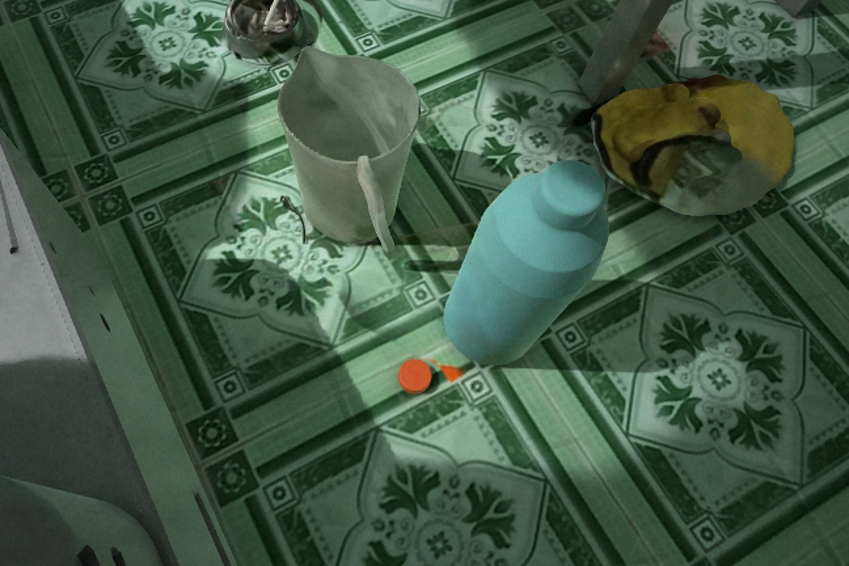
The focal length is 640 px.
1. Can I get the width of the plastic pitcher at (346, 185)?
4.0 inches.
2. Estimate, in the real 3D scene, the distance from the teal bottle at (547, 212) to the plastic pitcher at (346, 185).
7.6 inches.
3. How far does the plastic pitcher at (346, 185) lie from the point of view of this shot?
21.0 inches.
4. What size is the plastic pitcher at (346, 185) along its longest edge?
6.7 inches.
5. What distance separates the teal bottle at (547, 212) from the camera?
15.5 inches.
